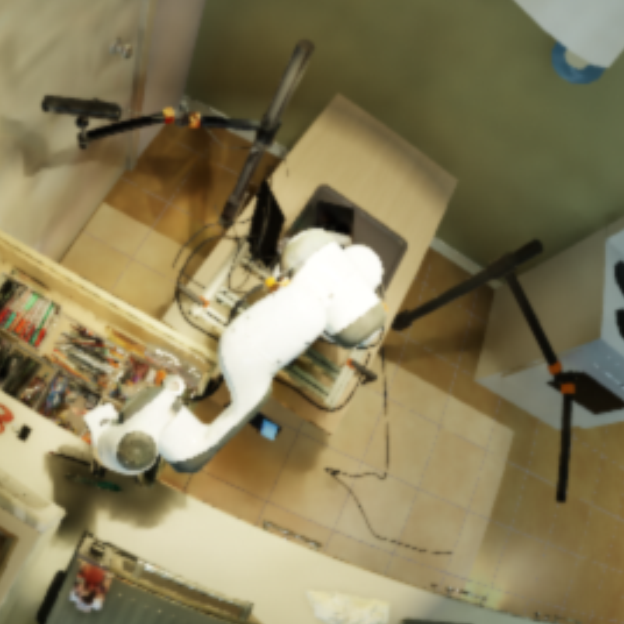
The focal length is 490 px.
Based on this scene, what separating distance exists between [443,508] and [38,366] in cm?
207.1

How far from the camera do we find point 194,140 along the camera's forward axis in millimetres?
2515

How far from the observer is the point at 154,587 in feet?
2.699

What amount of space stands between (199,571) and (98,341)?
694 mm

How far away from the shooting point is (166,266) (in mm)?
2249

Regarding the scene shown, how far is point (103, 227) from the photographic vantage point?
2.190 meters

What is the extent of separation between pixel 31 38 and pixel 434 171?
1571 mm

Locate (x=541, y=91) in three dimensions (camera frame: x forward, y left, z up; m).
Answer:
(1.723, -0.955, 0.879)

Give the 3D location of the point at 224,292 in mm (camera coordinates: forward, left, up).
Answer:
(1442, 259, 59)

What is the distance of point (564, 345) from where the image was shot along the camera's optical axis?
6.827 feet

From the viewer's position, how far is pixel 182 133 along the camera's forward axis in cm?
250.3

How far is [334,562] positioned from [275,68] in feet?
6.763

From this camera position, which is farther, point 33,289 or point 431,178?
point 431,178

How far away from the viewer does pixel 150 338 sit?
1.347m

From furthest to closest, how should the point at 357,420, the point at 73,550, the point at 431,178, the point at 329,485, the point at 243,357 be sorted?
the point at 357,420 → the point at 329,485 → the point at 431,178 → the point at 73,550 → the point at 243,357

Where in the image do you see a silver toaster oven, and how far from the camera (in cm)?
(147,601), 80.6 cm

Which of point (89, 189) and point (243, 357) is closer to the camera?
point (243, 357)

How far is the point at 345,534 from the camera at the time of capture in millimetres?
2172
